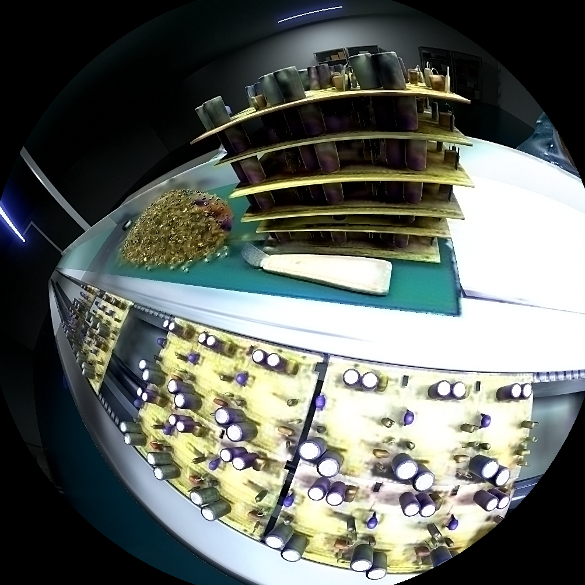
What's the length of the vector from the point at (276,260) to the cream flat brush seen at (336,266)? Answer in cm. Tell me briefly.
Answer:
Straight line: 5.1 cm.
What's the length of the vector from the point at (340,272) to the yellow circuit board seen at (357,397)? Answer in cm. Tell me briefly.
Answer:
Straight line: 8.4 cm.
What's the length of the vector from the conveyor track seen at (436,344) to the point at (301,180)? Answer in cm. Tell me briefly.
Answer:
Straight line: 12.9 cm.
